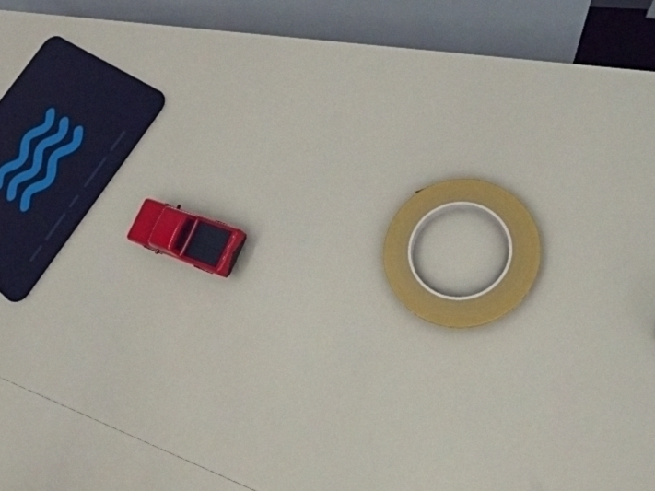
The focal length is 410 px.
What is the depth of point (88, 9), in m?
0.634
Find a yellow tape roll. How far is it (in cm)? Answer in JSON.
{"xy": [403, 285], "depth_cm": 31.5}
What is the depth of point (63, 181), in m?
0.428
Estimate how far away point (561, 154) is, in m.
0.323
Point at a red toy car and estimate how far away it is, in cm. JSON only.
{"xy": [195, 244], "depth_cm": 35.2}
